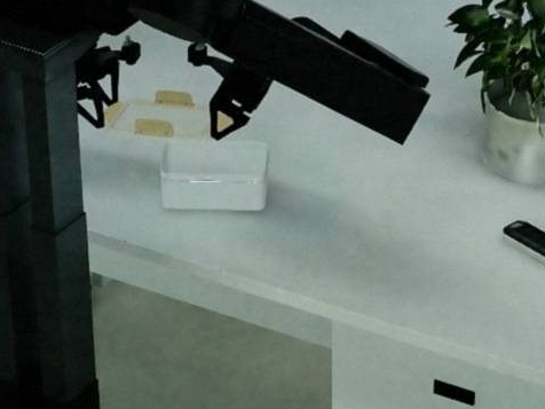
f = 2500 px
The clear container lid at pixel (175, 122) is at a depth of 3.99 meters.
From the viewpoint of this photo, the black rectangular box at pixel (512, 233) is 3.88 meters away.
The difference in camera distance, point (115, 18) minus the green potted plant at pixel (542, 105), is -0.59 meters.
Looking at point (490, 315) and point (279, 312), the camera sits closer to point (490, 315).
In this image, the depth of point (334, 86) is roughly 3.56 meters.
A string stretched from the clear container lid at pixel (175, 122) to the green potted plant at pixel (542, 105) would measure 0.60 meters.
